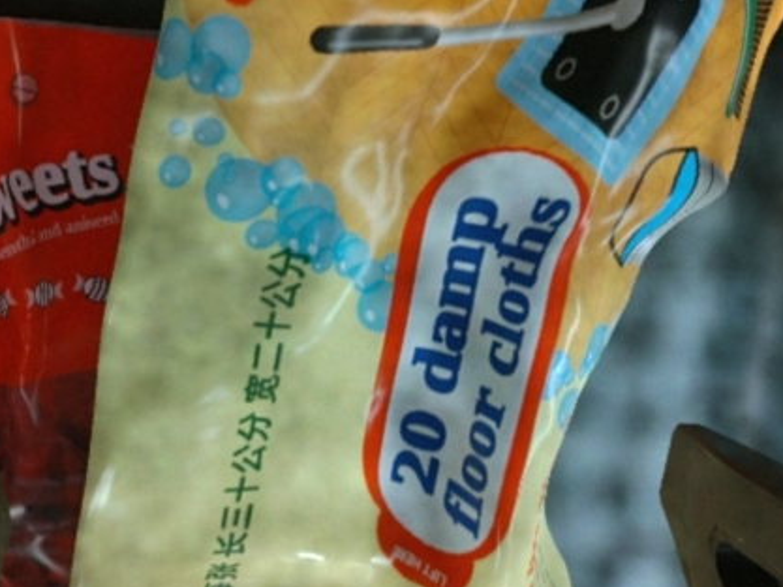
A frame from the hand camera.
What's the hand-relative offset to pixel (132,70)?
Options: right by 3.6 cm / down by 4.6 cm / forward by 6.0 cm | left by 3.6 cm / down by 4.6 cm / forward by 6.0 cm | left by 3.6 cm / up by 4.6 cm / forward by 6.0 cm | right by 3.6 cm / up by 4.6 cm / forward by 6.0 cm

left by 3.6 cm / up by 4.6 cm / forward by 6.0 cm

